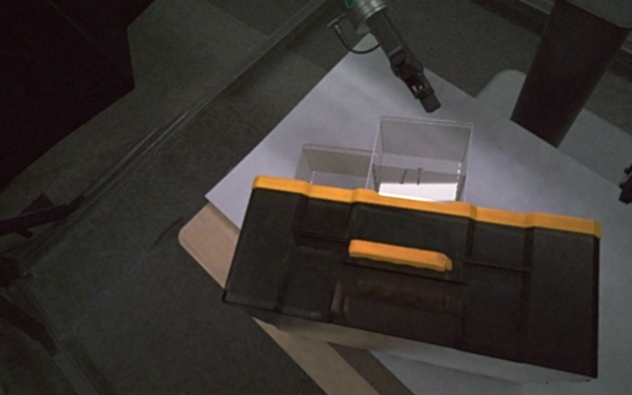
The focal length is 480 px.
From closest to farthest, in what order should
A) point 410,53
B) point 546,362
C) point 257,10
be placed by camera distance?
point 546,362 → point 410,53 → point 257,10

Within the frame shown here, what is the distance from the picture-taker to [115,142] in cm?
200.0

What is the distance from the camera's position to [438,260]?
47.3 centimetres

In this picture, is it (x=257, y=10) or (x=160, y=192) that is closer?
(x=160, y=192)

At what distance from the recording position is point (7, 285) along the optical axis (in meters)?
1.683

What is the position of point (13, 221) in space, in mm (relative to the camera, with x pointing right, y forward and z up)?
(-1016, 1597, -82)

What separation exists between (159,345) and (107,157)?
825 millimetres

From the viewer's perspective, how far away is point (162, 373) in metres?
1.597

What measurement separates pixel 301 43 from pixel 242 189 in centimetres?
126.0

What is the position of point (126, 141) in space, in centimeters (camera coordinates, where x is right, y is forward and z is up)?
(-79.5, 199.1, 23.3)

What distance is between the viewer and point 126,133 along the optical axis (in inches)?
79.04

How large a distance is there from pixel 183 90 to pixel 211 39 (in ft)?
0.907

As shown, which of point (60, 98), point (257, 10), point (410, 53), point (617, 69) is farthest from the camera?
point (257, 10)

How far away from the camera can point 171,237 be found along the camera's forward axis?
1.783m

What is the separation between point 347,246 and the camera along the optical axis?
52.9 cm

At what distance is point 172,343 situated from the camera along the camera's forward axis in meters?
1.629

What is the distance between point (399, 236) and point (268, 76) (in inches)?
62.29

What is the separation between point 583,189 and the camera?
818 millimetres

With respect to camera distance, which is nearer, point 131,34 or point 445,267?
point 445,267

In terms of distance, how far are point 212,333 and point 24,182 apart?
1103 millimetres

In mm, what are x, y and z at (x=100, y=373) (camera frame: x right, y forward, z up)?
(-741, 1637, -605)

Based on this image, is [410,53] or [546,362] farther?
[410,53]

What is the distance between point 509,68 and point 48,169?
75.23 inches
